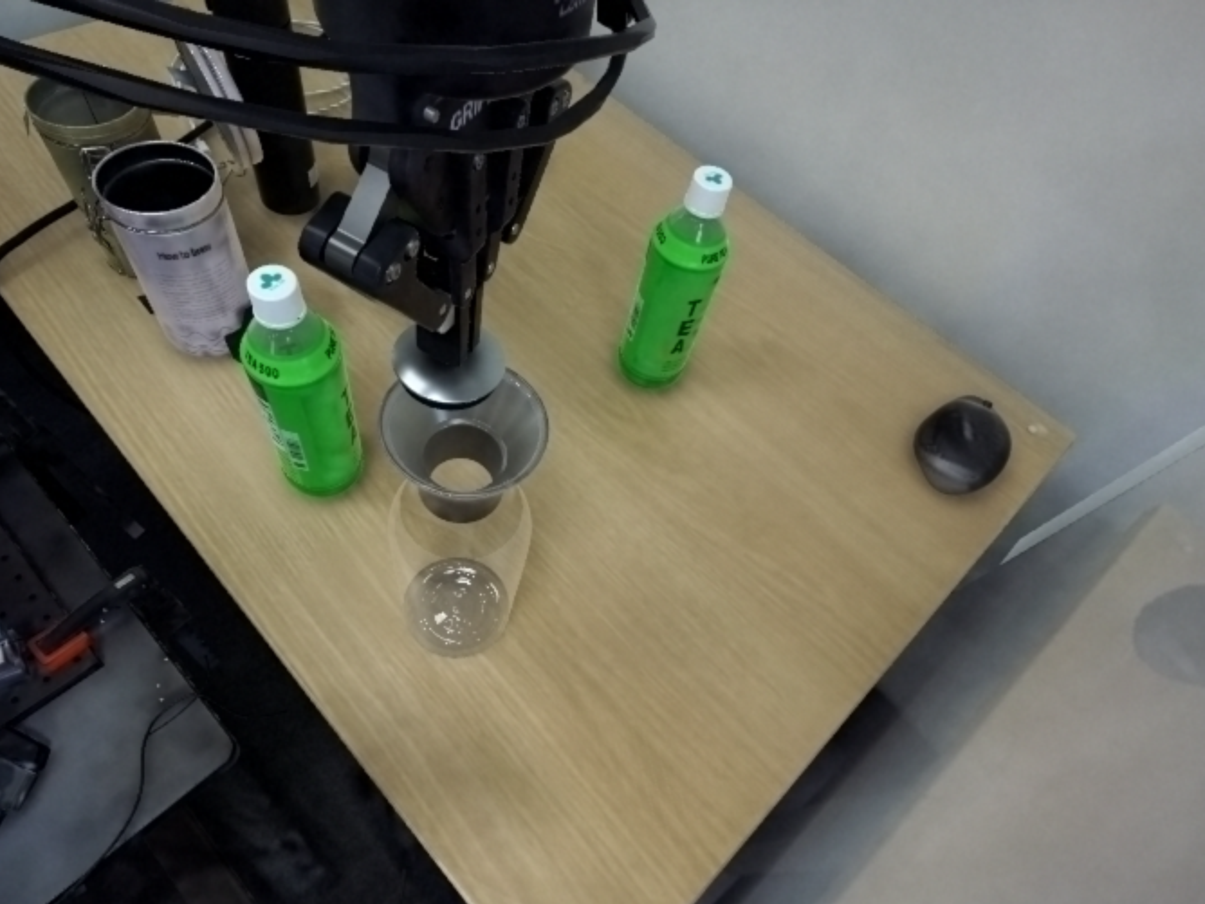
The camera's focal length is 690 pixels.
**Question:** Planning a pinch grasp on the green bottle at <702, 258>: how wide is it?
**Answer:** 2.6 inches

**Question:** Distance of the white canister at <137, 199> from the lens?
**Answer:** 22.4 inches

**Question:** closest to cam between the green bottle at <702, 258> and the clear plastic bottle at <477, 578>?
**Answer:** The clear plastic bottle

